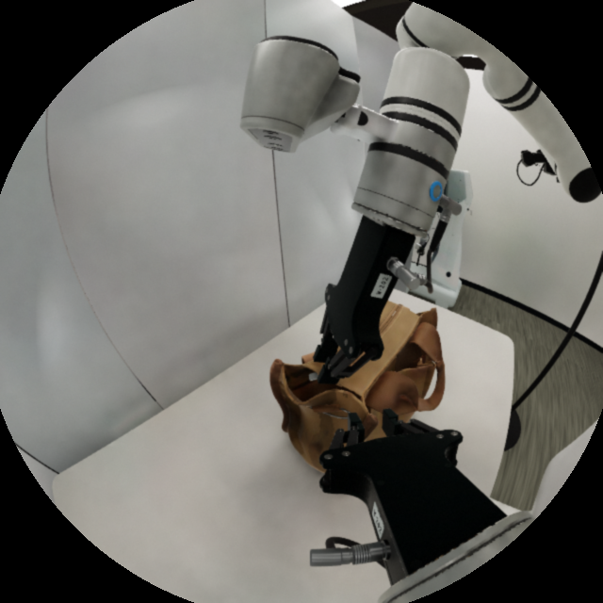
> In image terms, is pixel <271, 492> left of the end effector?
Yes
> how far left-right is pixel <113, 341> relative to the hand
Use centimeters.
Left by 39.8 cm
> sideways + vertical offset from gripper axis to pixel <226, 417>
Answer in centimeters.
Left by 21.2 cm, down by 9.8 cm
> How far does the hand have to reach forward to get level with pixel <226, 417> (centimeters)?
About 20.4 cm
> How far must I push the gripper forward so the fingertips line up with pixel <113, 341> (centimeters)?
About 10.1 cm
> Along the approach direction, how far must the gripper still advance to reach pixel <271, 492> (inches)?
About 3.9 in
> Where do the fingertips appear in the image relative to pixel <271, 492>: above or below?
Above
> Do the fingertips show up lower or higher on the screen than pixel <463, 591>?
Higher
